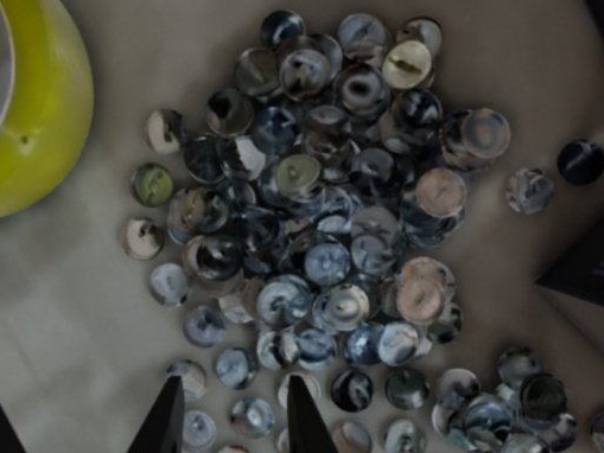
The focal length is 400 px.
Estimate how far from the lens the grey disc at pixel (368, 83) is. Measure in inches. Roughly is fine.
~7 inches.
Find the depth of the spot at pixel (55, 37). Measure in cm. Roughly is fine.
~13 centimetres.
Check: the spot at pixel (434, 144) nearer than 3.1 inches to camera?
Nope.
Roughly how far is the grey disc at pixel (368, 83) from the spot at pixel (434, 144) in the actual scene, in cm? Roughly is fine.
~4 centimetres.
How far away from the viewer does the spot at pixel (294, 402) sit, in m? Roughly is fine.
~0.10 metres.
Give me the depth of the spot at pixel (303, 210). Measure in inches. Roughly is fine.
~7 inches.
